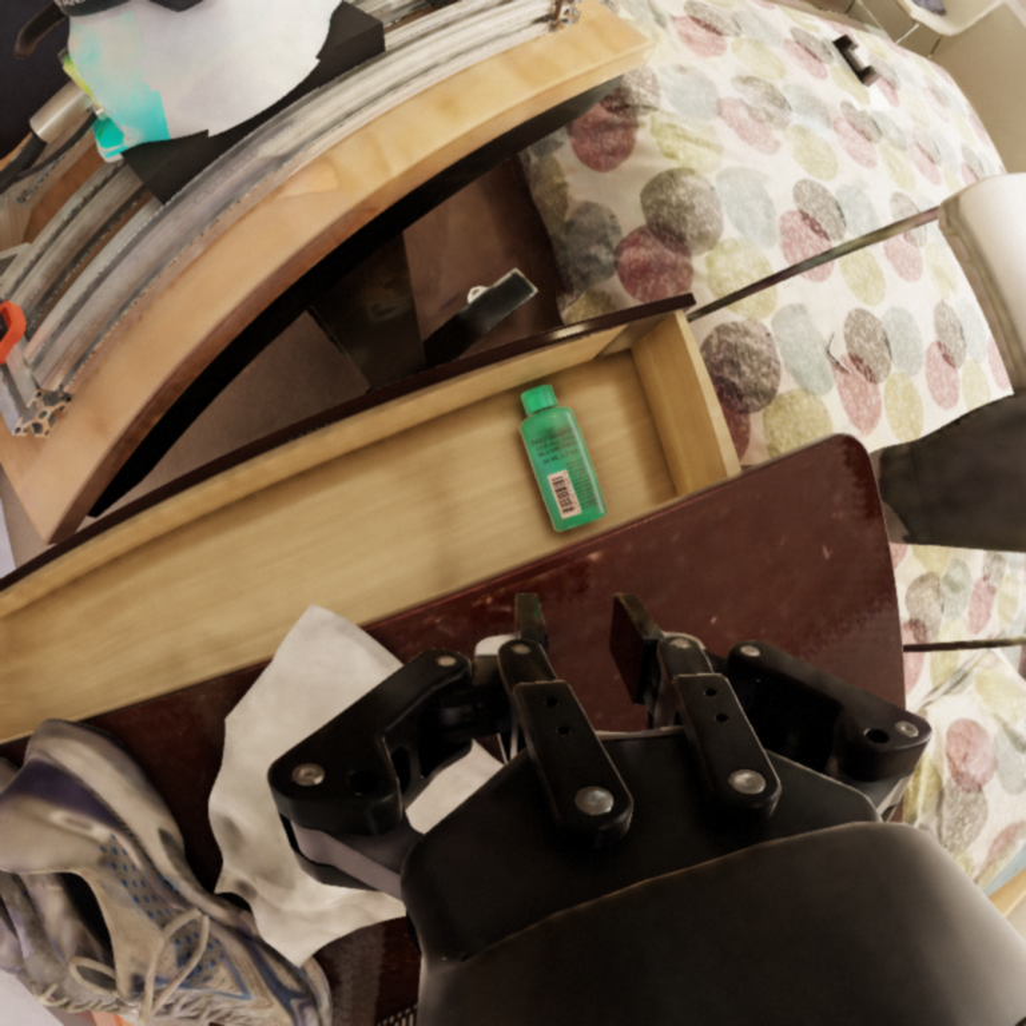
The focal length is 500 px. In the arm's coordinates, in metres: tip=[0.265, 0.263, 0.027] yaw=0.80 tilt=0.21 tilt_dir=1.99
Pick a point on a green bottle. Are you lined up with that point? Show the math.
Green bottle: at (563, 468)
Going straight down, the gripper lands at: (545, 592)
Gap right in the image ~ 0.031 m
Gap up in the image ~ 0.062 m
Image right, in the arm's axes = (cos(yaw), sin(yaw)) = (cos(0.80), sin(0.80)) = (0.697, 0.717)
Image up, in the arm's axes = (-sin(yaw), cos(yaw)) = (-0.717, 0.697)
Move = gap right * image right + gap up * image up = 0.031 * (0.697, 0.717) + 0.062 * (-0.717, 0.697) = (-0.023, 0.065) m
New position = tip + move = (0.265, 0.263) + (-0.023, 0.065) = (0.242, 0.328) m
Distance to move = sqrt((-0.023)**2 + 0.065**2) = 0.069 m
Lined up (within 0.02 m)? 0.069 >= 0.02, so no
